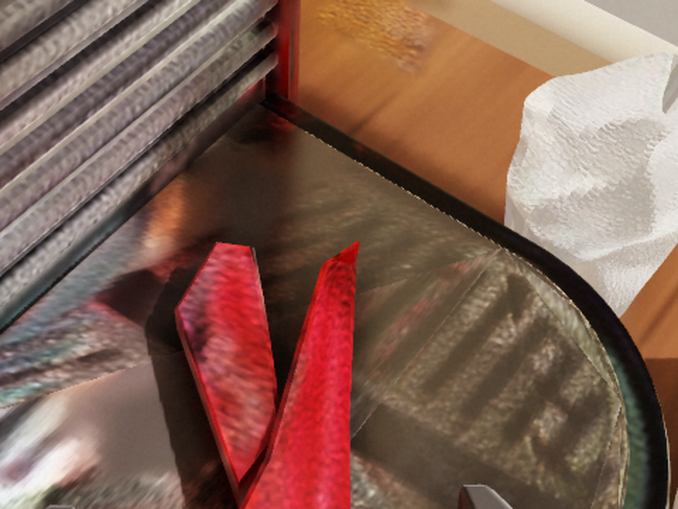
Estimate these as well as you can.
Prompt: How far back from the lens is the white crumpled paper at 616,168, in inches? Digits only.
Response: 6.8

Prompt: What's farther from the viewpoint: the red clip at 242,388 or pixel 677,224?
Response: pixel 677,224

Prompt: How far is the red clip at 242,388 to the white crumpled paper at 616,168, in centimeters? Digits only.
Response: 7.4

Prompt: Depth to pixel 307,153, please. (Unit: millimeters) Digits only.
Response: 173

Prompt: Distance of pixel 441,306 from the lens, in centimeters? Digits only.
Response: 15.5

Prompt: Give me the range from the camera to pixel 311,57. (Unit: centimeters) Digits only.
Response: 27.7

